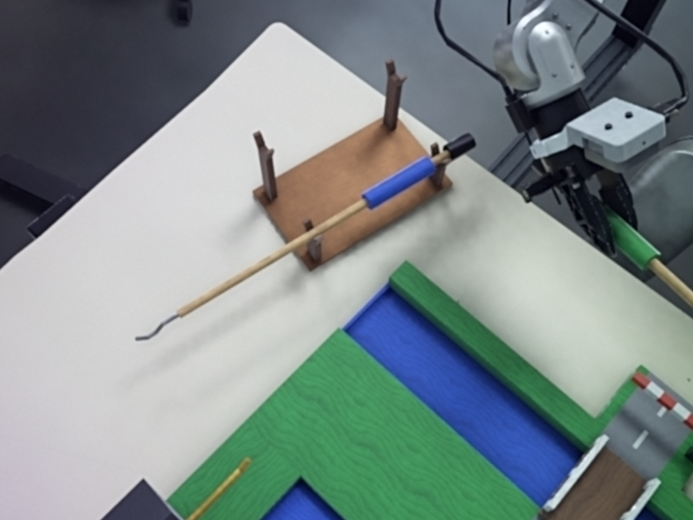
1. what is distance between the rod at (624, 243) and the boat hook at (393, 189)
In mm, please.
234 millimetres.
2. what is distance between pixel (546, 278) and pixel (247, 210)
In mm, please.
321 millimetres.
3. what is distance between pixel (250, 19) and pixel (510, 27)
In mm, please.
1407 millimetres.
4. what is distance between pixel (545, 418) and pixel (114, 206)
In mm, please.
488 millimetres.
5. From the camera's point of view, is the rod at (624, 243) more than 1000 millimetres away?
Nope.
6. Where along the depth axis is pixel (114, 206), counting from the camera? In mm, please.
833 millimetres.
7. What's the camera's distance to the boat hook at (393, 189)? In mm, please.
781 millimetres.
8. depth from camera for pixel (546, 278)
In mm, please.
807 millimetres.
